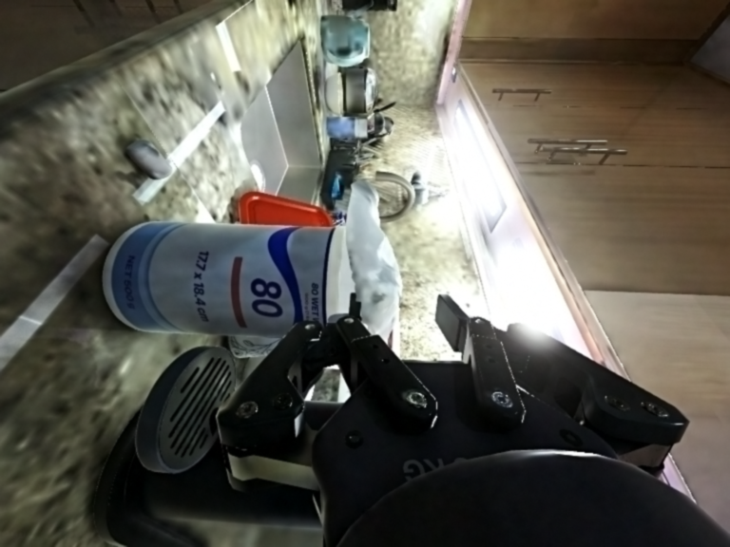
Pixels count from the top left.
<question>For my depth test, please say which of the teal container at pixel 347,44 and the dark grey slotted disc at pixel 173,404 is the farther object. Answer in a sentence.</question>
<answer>Ranking the teal container at pixel 347,44 and the dark grey slotted disc at pixel 173,404 by depth, the farther comes out as the teal container.</answer>
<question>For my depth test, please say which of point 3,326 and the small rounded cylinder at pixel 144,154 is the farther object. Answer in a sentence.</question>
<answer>Ranking point 3,326 and the small rounded cylinder at pixel 144,154 by depth, the farther comes out as the small rounded cylinder at pixel 144,154.</answer>
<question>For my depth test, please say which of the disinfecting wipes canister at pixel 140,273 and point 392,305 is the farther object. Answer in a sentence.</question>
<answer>Ranking the disinfecting wipes canister at pixel 140,273 and point 392,305 by depth, the farther comes out as the disinfecting wipes canister at pixel 140,273.</answer>
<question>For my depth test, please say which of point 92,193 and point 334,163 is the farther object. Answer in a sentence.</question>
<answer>Ranking point 92,193 and point 334,163 by depth, the farther comes out as point 334,163.</answer>
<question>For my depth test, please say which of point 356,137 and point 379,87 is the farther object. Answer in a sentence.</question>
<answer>Ranking point 356,137 and point 379,87 by depth, the farther comes out as point 379,87.</answer>
